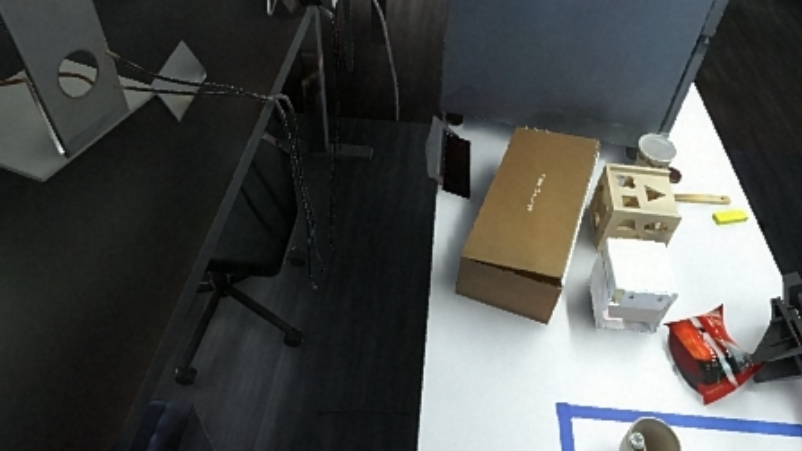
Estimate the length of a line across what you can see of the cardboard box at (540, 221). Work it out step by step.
True size ≈ 19.9 cm
Edges: (482, 202), (577, 234)
Size in pixels = sqrt((577 - 482)^2 + (234 - 202)^2) = 100 px
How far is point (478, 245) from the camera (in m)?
1.082
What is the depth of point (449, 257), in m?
1.222
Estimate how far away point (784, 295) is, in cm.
108.8
